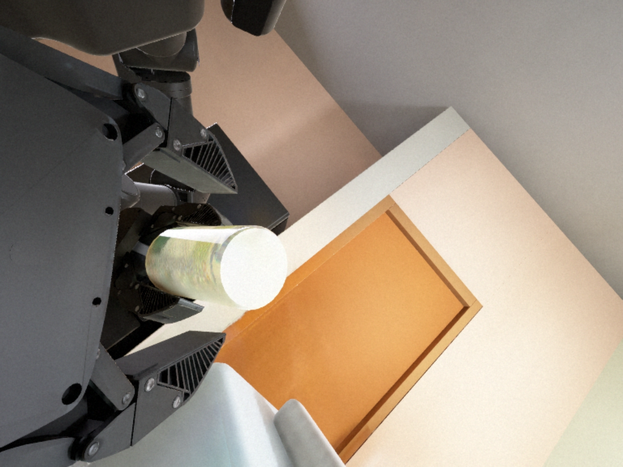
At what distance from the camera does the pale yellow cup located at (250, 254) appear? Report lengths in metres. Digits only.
0.165
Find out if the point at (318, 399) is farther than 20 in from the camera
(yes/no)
yes
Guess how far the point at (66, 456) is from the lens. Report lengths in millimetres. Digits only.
79
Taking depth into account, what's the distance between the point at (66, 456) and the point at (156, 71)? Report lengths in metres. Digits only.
0.622
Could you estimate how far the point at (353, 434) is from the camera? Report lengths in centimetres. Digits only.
95.0
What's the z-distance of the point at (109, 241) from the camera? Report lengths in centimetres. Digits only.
7.1
